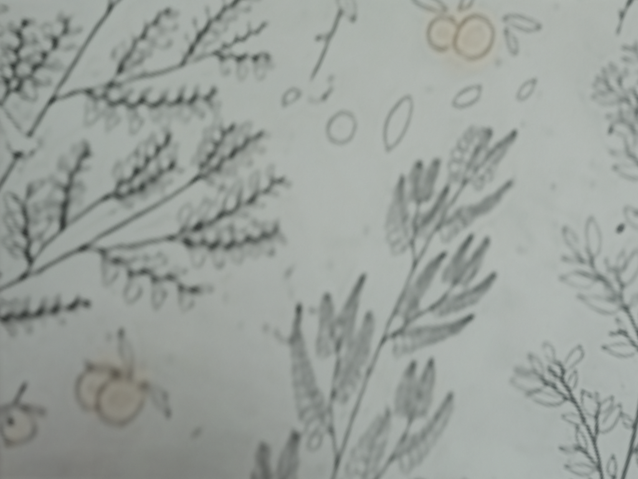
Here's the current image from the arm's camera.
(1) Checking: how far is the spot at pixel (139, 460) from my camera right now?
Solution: ~147 mm
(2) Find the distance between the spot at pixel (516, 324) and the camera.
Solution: ~150 mm
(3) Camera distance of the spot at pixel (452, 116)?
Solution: ~150 mm
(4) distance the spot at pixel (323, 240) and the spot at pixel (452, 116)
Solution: ~36 mm
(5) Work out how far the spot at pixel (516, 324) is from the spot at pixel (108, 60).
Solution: ~97 mm
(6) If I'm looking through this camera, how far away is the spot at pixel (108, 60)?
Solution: ~148 mm
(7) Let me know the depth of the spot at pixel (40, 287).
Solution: ~147 mm
